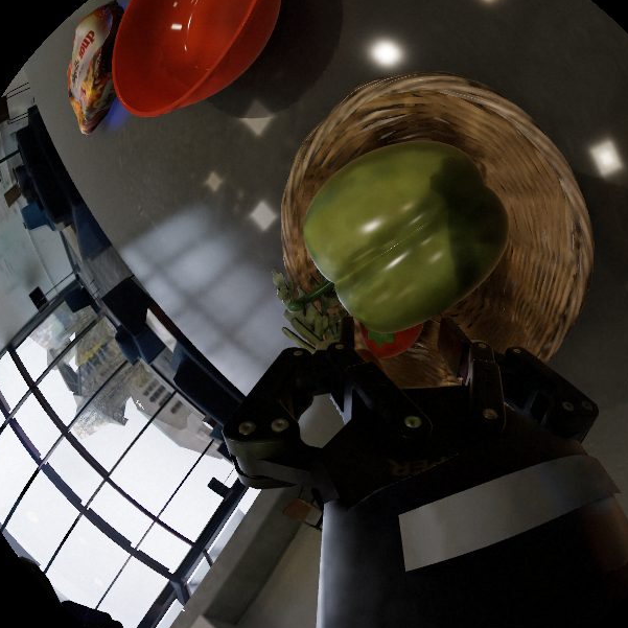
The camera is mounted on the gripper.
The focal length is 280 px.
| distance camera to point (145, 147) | 24 centimetres. |
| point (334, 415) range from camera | 40 centimetres. |
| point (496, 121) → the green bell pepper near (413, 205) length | 5 centimetres. |
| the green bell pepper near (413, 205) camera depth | 8 centimetres. |
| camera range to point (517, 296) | 13 centimetres. |
